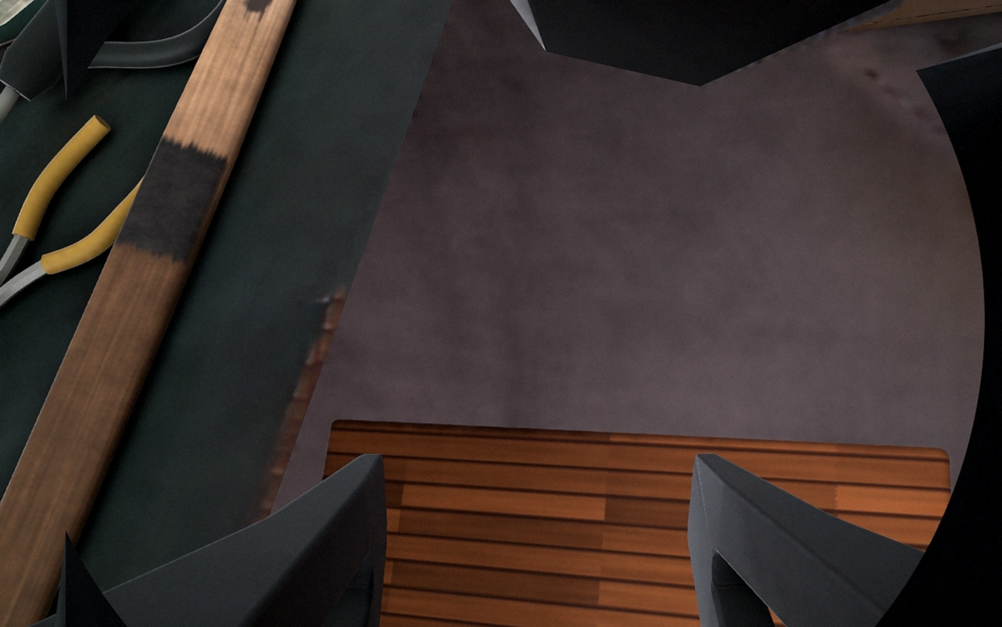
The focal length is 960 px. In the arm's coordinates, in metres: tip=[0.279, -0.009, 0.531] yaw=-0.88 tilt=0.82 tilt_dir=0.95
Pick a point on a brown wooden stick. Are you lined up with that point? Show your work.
Brown wooden stick: at (199, 179)
Where the gripper would land if it went straight down: (721, 619)
Error right in the image ≈ -0.152 m
Error up in the image ≈ 0.138 m
Image right, in the arm's axes = (cos(yaw), sin(yaw)) = (cos(-0.88), sin(-0.88)) = (0.637, -0.771)
Image up, in the arm's axes = (-sin(yaw), cos(yaw)) = (0.771, 0.637)
Move = error right · image right + error up · image up = -0.152 · (0.637, -0.771) + 0.138 · (0.771, 0.637) = (0.010, 0.205) m
New position = tip + move = (0.279, -0.009) + (0.010, 0.205) = (0.289, 0.196) m
Distance to move = √(0.010² + 0.205²) = 0.205 m
Lined up (within 0.02 m)? 0.205 ≥ 0.02, so no
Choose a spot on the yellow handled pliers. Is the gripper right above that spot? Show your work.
Yellow handled pliers: at (45, 183)
Where the gripper would land if it went straight down: (721, 619)
Error right in the image ≈ -0.220 m
Error up in the image ≈ 0.147 m
Image right, in the arm's axes = (cos(yaw), sin(yaw)) = (cos(-0.88), sin(-0.88)) = (0.637, -0.771)
Image up, in the arm's axes = (-sin(yaw), cos(yaw)) = (0.771, 0.637)
Move = error right · image right + error up · image up = -0.220 · (0.637, -0.771) + 0.147 · (0.771, 0.637) = (-0.027, 0.263) m
New position = tip + move = (0.279, -0.009) + (-0.027, 0.263) = (0.252, 0.254) m
Distance to move = √((-0.027)² + 0.263²) = 0.264 m
Lined up (within 0.02 m)? 0.264 ≥ 0.02, so no
